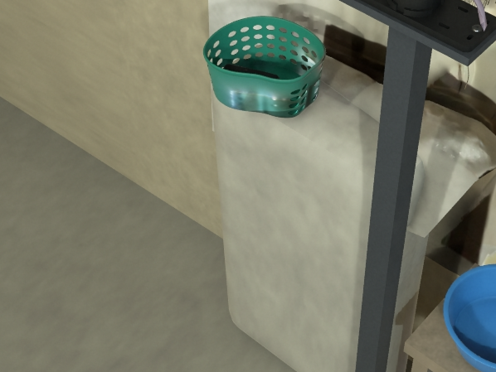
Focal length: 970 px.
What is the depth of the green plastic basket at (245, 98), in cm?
167.9
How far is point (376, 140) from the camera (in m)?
1.65
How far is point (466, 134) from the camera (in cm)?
158.1
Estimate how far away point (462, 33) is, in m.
1.13
